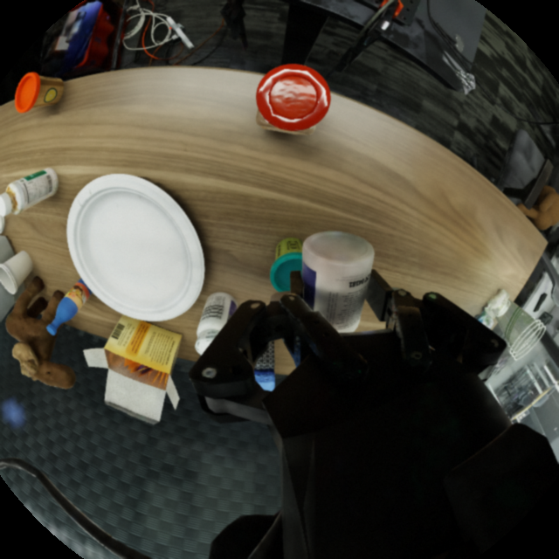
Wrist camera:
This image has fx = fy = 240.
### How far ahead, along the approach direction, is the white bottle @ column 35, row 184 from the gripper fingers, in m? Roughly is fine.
0.04 meters

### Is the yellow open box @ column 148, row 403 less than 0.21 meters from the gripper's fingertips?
Nope

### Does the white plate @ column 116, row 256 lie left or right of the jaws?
Left

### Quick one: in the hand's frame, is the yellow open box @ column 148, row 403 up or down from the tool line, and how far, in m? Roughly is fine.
Down: 0.26 meters

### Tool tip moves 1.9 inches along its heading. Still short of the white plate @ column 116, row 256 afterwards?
Yep

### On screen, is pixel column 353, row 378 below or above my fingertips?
Below

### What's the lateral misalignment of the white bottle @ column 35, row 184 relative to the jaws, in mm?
Left: 342 millimeters

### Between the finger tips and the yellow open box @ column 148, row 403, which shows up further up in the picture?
The finger tips

